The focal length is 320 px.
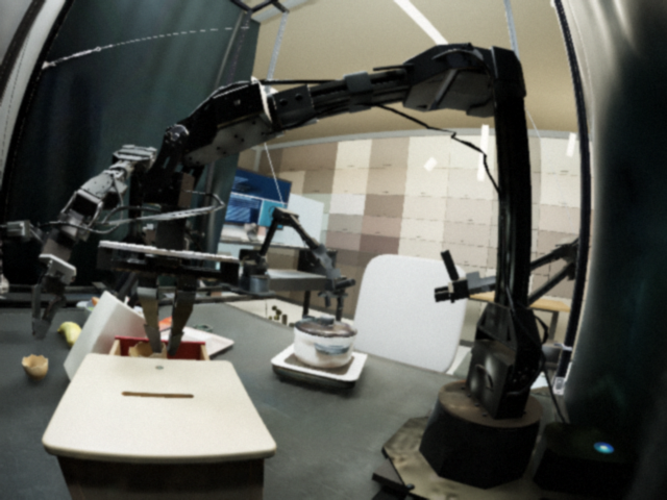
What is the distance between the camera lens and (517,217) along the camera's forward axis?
265 millimetres

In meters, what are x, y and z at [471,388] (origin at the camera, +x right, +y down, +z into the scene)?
(0.157, 0.157, 0.312)

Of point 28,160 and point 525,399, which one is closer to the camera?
point 525,399

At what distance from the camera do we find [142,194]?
0.735 meters

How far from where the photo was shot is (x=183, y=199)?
29.5 cm

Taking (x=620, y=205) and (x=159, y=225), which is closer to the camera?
(x=159, y=225)

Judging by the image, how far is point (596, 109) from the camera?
362 millimetres

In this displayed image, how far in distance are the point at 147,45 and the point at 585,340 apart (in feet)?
4.804

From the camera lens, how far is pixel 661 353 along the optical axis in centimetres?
18.3

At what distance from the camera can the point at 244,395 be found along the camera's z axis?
23.1 cm

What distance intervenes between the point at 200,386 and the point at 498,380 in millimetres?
270

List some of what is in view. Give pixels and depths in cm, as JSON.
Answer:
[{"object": "brown round toy", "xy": [35, 371], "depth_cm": 27.2}, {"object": "smoked pot lid", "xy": [322, 329], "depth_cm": 52.0}, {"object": "white cooker", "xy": [285, 359], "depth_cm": 53.0}, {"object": "white toy pot", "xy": [320, 354], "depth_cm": 50.6}]

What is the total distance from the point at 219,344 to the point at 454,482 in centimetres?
53.8

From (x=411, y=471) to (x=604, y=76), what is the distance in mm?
601

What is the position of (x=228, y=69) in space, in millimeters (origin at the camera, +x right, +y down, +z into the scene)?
(-458, -791, 1173)

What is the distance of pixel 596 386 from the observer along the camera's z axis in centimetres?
30.9

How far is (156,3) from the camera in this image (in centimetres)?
79.5

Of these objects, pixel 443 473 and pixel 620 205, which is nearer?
pixel 443 473
